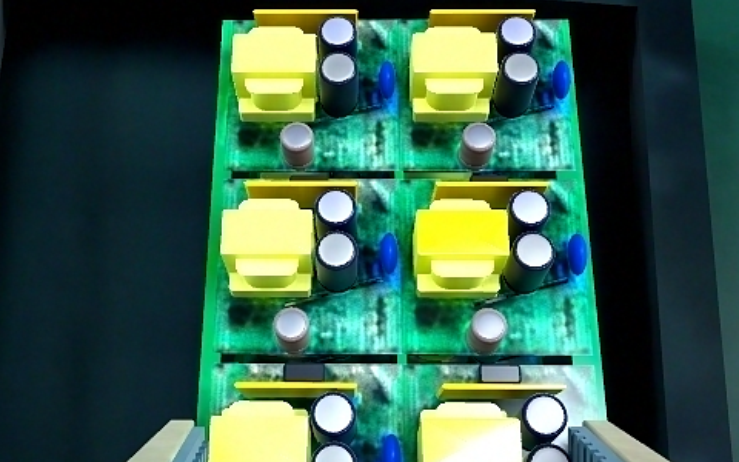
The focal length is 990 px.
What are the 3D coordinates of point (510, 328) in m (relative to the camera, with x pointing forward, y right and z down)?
(0.194, 0.027, 0.019)

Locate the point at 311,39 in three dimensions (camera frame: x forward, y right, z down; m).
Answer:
(0.201, -0.012, -0.039)

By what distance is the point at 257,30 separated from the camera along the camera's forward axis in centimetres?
20.5

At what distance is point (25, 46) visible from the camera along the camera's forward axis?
281 millimetres

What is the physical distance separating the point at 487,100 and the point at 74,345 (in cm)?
12.1

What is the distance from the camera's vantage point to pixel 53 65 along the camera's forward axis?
0.915ft

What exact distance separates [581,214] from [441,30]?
48 millimetres

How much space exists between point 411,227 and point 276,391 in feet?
0.15

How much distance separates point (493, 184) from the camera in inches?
7.48

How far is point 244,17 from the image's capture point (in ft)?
0.94

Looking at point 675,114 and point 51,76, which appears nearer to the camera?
point 675,114

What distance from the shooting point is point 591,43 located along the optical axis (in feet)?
0.94

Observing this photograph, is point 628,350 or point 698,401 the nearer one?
point 698,401

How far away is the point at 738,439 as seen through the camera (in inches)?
9.85

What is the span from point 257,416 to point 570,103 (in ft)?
0.31

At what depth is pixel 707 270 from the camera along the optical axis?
21.7 centimetres

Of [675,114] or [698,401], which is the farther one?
[675,114]
